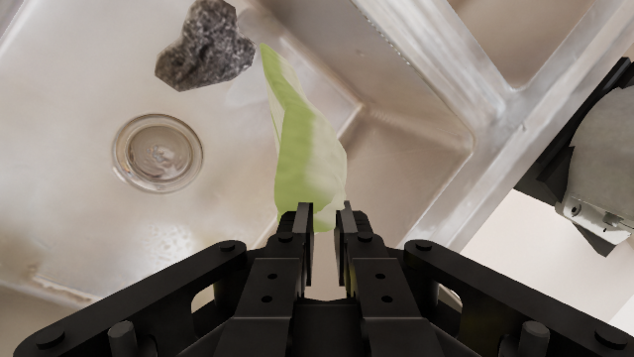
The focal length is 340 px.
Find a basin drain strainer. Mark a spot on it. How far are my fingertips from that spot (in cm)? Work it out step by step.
Where the fingertips would meet: at (324, 226), depth ≈ 15.2 cm
Basin drain strainer: at (157, 147), depth ≈ 48.9 cm
Ahead = object depth - fingertip depth = 48.9 - 15.2 = 33.7 cm
Right of the fingertips ≈ -23.6 cm
Down from the fingertips ≈ -6.7 cm
Straight-line distance = √(ahead² + right² + down²) = √(33.7² + (-23.6)² + (-6.7)²) = 41.7 cm
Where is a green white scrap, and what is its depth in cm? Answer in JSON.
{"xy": [304, 136], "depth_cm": 15.1}
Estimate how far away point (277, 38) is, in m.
0.446
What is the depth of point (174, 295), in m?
0.086
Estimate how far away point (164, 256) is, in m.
0.508
